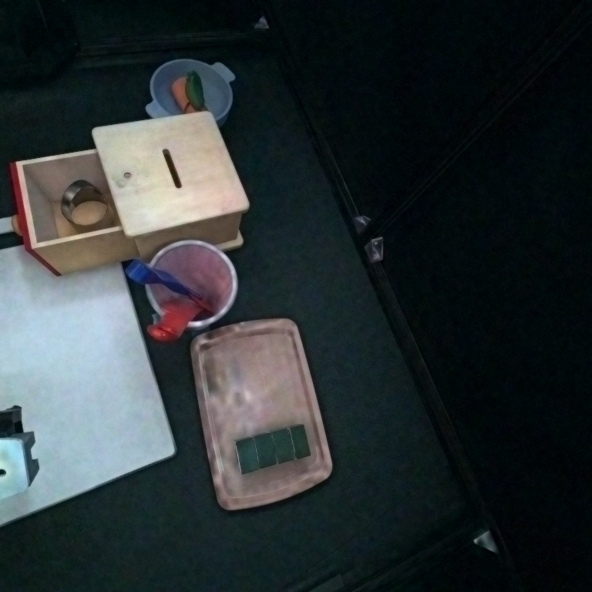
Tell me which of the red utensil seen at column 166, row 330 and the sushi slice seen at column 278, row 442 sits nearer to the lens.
The red utensil
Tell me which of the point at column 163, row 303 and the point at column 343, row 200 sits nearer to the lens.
The point at column 163, row 303
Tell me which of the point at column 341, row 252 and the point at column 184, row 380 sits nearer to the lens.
The point at column 184, row 380
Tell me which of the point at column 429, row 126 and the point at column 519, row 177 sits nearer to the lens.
The point at column 519, row 177
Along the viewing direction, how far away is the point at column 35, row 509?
427 millimetres
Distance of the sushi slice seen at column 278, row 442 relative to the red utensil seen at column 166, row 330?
210 millimetres
